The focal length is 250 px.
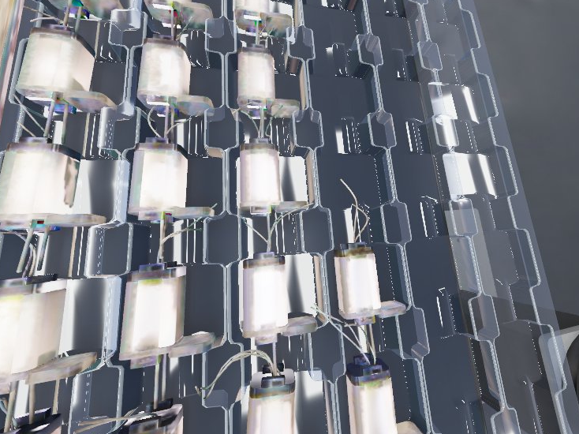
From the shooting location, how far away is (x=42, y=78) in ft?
0.539

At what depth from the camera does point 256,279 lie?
0.513 ft

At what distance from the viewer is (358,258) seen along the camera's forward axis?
0.159 m

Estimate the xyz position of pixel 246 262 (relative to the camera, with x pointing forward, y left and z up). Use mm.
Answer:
(158, 20, -24)

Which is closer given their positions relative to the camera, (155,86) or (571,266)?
(155,86)

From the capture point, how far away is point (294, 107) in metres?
0.172

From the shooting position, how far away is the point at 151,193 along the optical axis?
6.28 inches

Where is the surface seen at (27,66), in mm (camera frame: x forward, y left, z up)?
(165, 141, 87)

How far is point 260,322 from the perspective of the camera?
15.4 cm

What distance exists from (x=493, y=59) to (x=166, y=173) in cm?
169.5

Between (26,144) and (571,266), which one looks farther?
(571,266)

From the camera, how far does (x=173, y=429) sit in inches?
5.94

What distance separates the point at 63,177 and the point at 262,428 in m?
0.170

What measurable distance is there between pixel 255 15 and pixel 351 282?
19.8 cm

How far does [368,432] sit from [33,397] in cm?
16.9

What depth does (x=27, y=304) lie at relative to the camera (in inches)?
6.01

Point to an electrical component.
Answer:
(266, 405)
